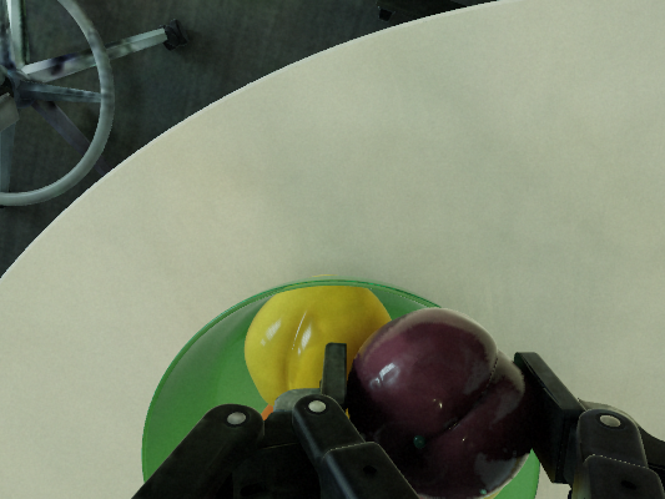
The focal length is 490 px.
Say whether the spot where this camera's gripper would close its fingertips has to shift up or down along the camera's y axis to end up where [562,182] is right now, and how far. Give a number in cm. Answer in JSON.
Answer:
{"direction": "up", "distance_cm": 7.5}

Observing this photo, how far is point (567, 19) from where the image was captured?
9.01 inches

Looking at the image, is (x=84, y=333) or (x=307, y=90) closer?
(x=307, y=90)

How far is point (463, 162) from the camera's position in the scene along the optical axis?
0.245m

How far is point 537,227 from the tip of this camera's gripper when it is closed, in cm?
12.2

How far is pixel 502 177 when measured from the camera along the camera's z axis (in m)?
0.246

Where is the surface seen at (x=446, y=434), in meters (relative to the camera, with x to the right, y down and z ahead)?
(0.029, 0.048, 0.127)

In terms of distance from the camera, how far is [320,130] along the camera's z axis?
0.798ft

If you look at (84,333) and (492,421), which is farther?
(84,333)

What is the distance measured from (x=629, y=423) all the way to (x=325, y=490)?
0.240 feet

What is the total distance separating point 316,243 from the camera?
0.256m

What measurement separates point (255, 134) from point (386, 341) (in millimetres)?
144

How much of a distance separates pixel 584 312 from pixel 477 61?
140mm

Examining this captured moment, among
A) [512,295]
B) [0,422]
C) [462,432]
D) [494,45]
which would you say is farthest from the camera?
[0,422]

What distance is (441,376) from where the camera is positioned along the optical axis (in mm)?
128

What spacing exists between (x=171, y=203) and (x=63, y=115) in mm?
1085

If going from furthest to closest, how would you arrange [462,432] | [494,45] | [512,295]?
[512,295], [494,45], [462,432]

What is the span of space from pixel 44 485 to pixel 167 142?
0.734 ft

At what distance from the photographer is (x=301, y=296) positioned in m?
0.190

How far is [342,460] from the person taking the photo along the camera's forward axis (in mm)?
92

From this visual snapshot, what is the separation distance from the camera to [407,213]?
25.1 centimetres

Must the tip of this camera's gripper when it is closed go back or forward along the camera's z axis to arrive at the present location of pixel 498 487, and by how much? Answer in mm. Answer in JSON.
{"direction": "back", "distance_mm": 37}

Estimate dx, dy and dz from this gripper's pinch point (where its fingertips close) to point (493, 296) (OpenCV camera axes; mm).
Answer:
(52, -18, 92)

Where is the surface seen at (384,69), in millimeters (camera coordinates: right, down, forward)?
(25, -86, 236)

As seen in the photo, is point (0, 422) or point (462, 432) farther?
point (0, 422)

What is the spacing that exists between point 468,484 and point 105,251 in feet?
0.703

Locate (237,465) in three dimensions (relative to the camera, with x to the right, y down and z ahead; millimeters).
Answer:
(-20, 46, 104)
